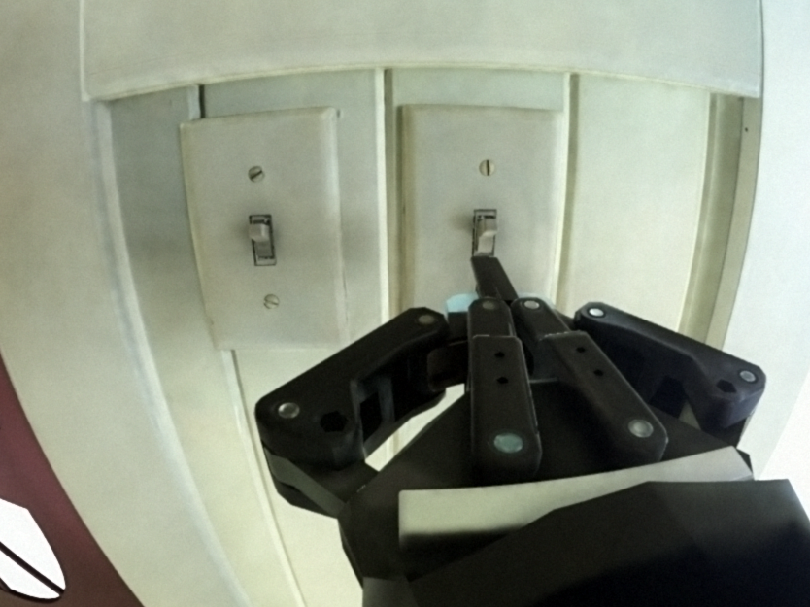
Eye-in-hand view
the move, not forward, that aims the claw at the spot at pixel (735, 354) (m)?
Right: 0.166 m, down: 0.061 m
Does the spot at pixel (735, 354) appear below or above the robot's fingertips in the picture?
Below
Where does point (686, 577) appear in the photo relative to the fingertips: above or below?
Below
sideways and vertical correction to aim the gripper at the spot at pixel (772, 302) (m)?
Right: 0.188 m, down: 0.029 m
